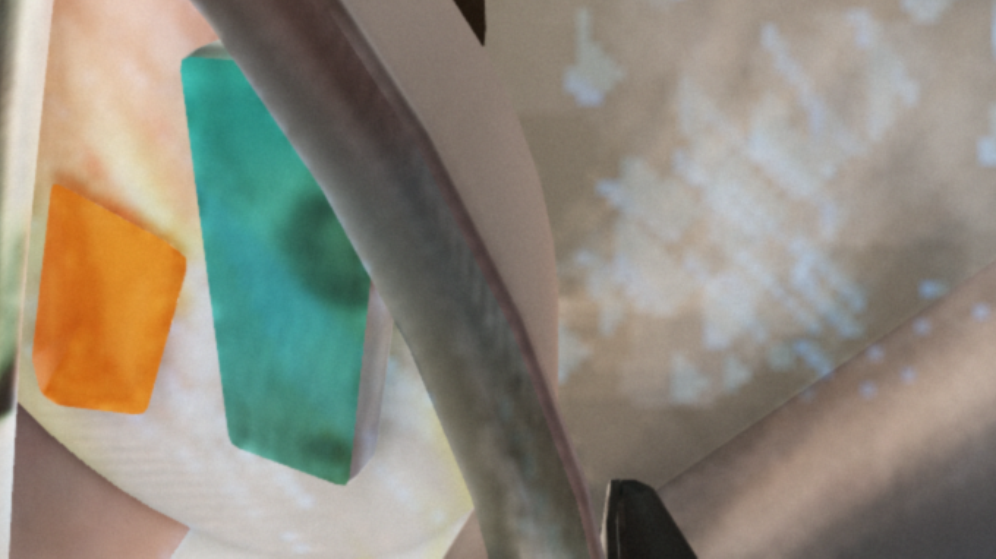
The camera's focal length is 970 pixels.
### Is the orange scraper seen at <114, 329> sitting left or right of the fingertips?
left

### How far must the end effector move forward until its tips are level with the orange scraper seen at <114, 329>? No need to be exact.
6 centimetres

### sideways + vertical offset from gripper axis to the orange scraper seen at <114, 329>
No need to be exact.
8 centimetres left / 2 centimetres down

